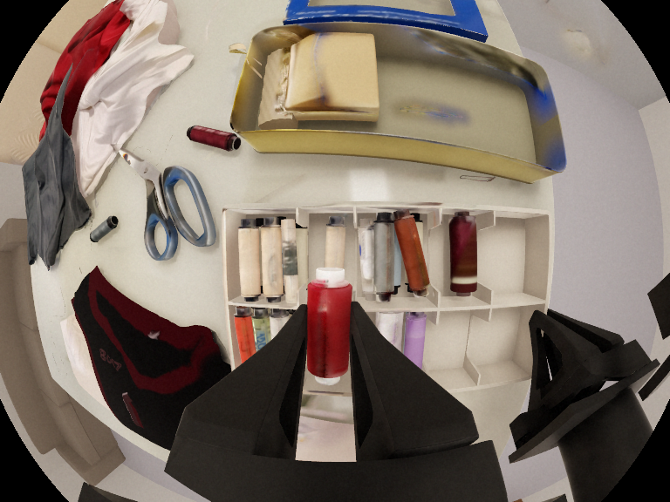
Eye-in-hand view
How long would a straight line from the brown thread spool seen at (409, 227) to the large red thread spool seen at (329, 336) be? The distance from the brown thread spool seen at (409, 227) to the large red thread spool seen at (329, 336) is 90 mm.
Please determine whether the large red thread spool seen at (329, 336) is closer to the camera than the gold rectangular tin seen at (453, 91). (Y/N) Y
how far away is the crumpled white cloth seen at (112, 89) from the camera in this shot From where the picture was taken, the crumpled white cloth seen at (112, 89) is about 157 mm away.
Is the camera more than 100 mm away from the point at (287, 339)? (Y/N) N
What's the 3D distance the gold rectangular tin seen at (453, 91) to the crumpled white cloth seen at (112, 89)? Measured in 3D, the distance from the gold rectangular tin seen at (453, 91) to the crumpled white cloth seen at (112, 89) is 351 mm.
